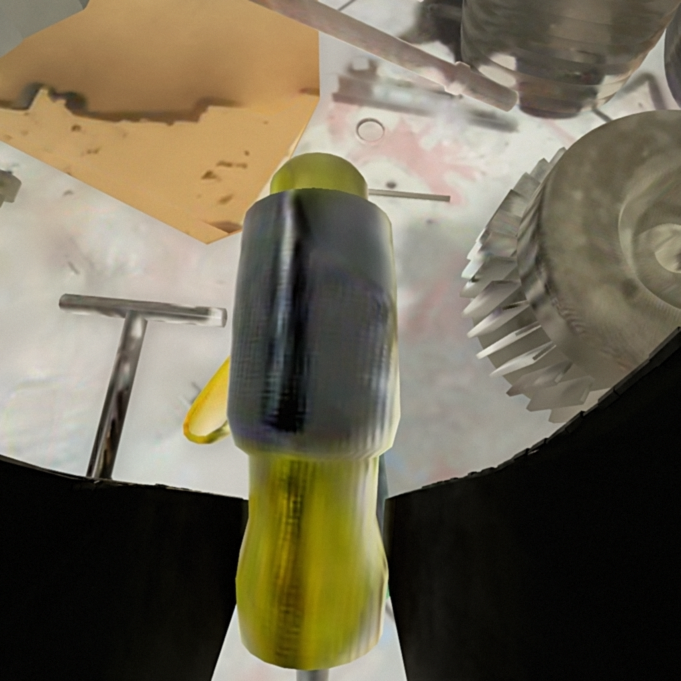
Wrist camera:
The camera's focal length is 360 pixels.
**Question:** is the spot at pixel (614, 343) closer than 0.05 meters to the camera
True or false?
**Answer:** false

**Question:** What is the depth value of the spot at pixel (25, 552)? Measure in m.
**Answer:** around 0.027 meters

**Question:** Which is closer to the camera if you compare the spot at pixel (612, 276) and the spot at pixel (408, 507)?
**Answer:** the spot at pixel (408, 507)

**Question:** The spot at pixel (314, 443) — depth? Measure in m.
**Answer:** around 0.066 meters

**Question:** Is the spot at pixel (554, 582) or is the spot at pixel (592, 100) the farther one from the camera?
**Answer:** the spot at pixel (592, 100)

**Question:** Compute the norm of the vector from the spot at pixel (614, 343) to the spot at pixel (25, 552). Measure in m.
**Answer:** around 0.145 meters

